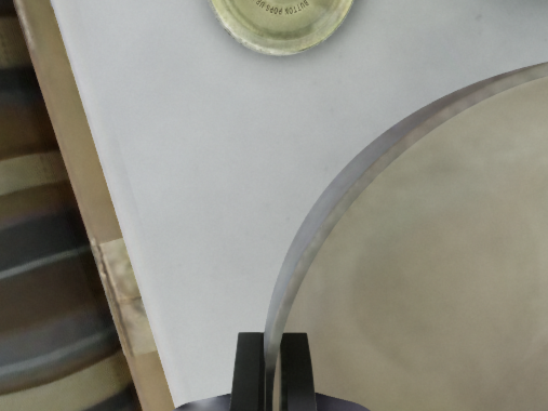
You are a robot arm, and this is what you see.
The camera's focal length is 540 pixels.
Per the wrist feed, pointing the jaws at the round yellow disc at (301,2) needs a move up.
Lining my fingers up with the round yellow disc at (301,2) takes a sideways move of 1.2 centimetres right.
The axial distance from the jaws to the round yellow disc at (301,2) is 12.9 centimetres.
